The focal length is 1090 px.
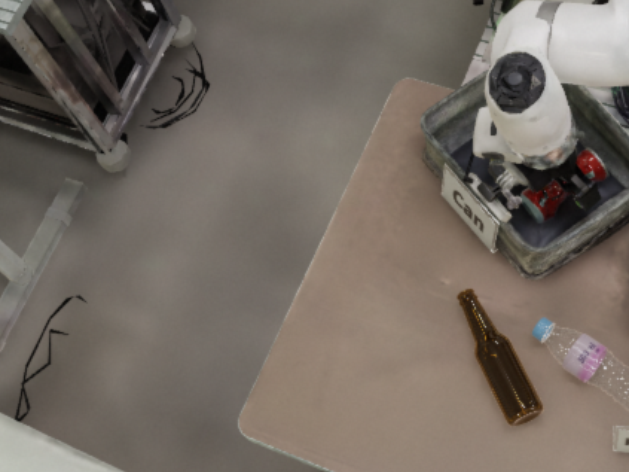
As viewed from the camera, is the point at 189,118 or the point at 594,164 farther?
the point at 189,118

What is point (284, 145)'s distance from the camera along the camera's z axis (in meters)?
2.700

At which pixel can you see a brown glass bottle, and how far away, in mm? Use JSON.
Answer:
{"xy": [497, 362], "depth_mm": 1434}

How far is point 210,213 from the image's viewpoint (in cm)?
266.4

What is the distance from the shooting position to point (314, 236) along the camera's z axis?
2.584 meters

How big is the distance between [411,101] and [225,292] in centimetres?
101.7

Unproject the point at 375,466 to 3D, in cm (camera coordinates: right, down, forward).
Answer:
(8.1, 30.7, 146.5)

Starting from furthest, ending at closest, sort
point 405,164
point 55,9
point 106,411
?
point 106,411
point 55,9
point 405,164

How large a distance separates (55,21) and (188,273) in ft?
2.179

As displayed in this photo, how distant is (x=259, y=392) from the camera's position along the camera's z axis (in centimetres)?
153.9

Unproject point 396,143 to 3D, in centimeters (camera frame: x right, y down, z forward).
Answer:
(12.5, -14.0, 165.6)

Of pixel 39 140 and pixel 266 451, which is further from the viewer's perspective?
pixel 39 140

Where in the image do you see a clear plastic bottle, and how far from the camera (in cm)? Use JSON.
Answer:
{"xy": [622, 381], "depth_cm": 139.5}

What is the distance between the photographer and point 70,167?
2798 millimetres

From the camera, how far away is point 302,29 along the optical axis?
2832 mm

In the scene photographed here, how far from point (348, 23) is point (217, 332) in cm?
87.9

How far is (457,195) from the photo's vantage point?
1.555 metres

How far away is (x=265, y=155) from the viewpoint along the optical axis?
2.699 m

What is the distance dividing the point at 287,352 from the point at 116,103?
1.261m
